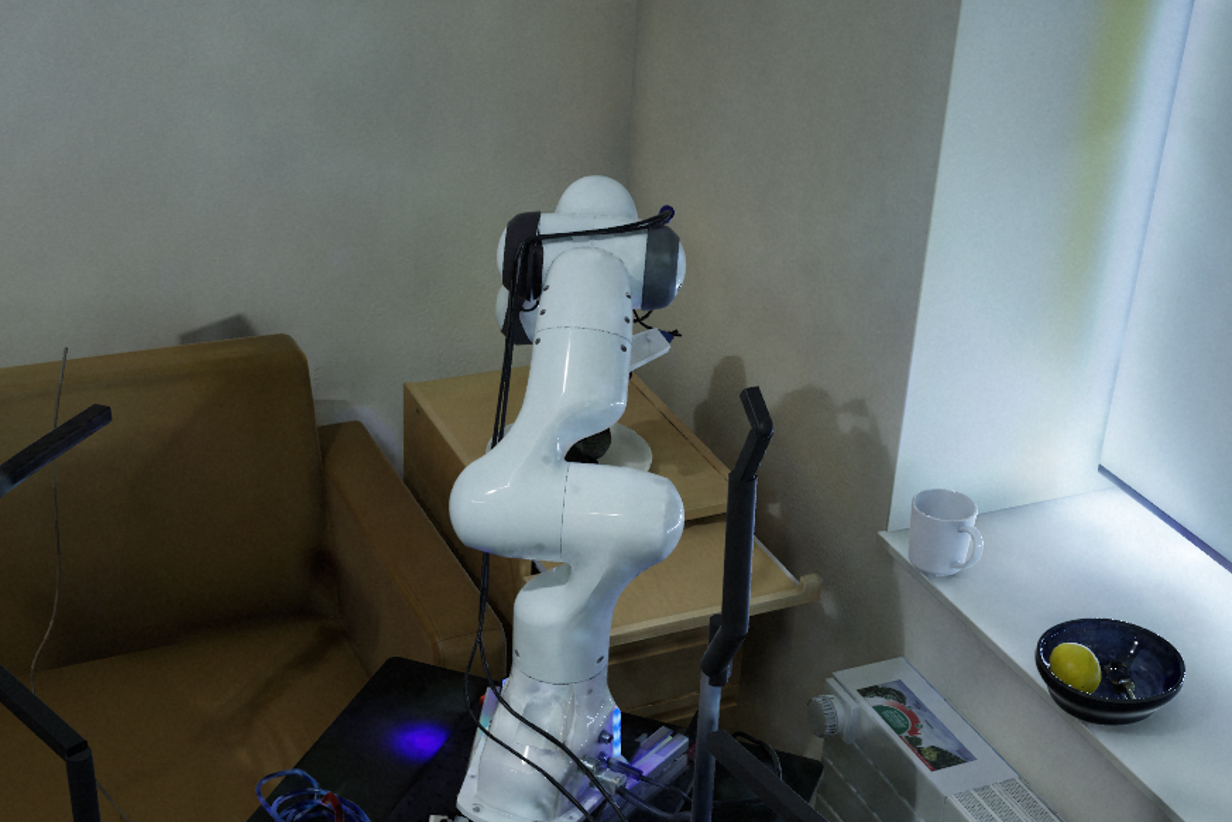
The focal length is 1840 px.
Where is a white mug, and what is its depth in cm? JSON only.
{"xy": [941, 548], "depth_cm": 257.7}
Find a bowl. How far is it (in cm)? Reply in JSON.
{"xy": [1115, 640], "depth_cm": 241.6}
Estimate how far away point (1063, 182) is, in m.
2.556
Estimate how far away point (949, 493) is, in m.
2.632
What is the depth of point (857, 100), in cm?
260.9
